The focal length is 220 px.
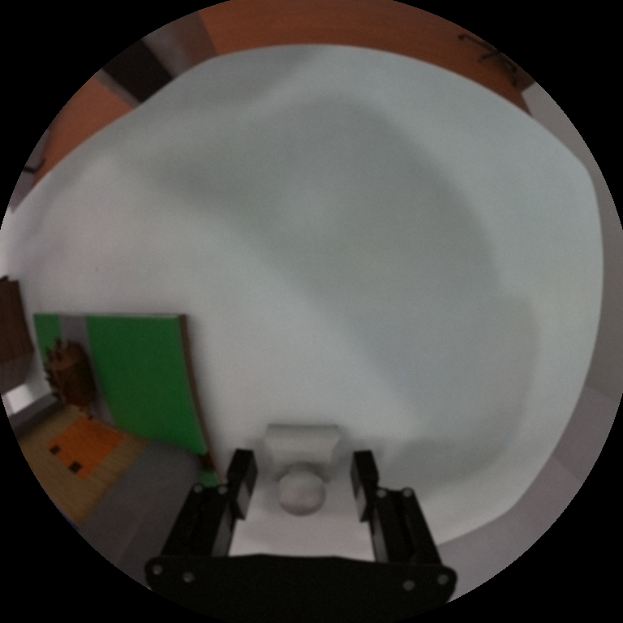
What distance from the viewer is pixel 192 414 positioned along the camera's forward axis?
8.8 centimetres

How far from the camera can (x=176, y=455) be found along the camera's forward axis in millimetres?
83

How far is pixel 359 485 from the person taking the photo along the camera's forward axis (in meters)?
0.07

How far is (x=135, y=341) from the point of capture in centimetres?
8.1

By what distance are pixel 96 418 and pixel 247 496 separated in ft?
0.46

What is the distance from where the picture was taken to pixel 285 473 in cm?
8.9

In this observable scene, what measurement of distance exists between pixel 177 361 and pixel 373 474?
96 millimetres

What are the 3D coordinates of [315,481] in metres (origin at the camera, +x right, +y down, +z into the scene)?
(0.002, 0.070, 0.072)

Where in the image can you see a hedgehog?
[73,387]

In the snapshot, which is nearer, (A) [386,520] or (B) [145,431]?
(A) [386,520]

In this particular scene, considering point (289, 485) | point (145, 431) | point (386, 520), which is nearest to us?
point (386, 520)

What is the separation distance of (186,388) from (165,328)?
0.03 meters

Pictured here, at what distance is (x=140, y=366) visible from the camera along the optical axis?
8.3 centimetres

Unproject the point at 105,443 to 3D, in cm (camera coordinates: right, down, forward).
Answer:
(-13.3, 8.5, 8.0)

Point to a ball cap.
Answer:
(300, 484)

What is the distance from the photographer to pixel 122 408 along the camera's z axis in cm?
8.9

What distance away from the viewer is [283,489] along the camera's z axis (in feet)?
0.22

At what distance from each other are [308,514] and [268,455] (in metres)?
0.04

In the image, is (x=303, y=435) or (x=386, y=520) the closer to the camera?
(x=386, y=520)
